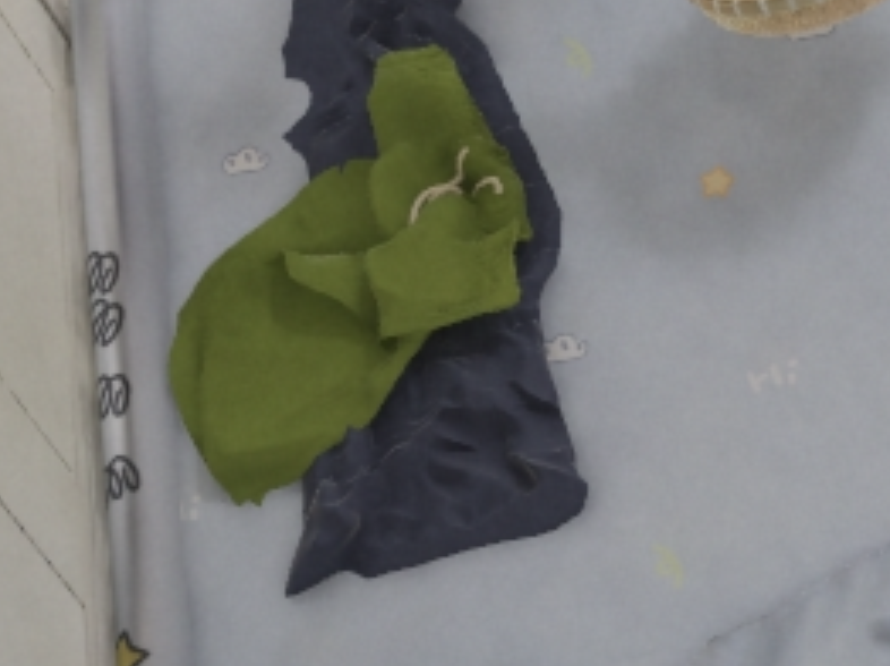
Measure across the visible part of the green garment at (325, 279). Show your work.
Physical size: about 41.5 cm
Opposite edges: (177, 400), (495, 142)
Size in pixels = sqrt((495 - 177)^2 + (400 - 142)^2) = 409 px
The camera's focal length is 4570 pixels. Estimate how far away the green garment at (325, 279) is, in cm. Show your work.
Distance from the camera = focal length * physical size / size in pixels = 4570 * 41.5 / 409 = 463.7 cm
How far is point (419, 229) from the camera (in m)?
4.553
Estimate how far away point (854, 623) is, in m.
4.282
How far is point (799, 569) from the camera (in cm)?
434.2
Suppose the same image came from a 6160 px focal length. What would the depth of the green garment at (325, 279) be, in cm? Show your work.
Distance from the camera = focal length * physical size / size in pixels = 6160 * 41.5 / 409 = 625.0 cm
